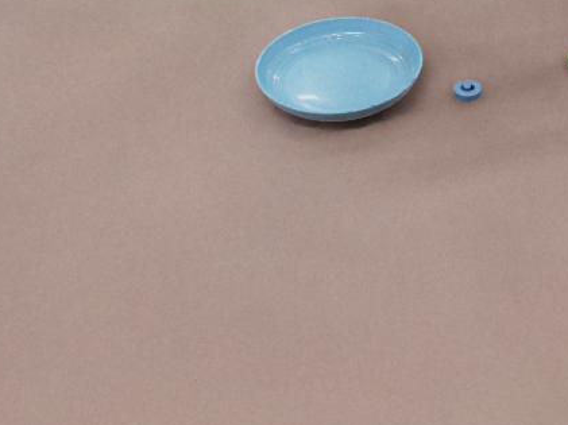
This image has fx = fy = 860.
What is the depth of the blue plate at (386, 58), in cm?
102.2
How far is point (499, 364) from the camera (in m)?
0.73
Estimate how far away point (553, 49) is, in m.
1.05
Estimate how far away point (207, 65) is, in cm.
107.6
